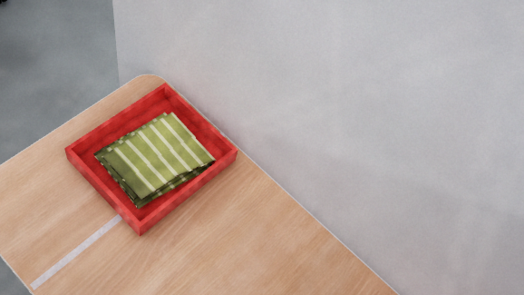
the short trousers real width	17.3 cm
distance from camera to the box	100.9 cm
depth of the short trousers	99.3 cm
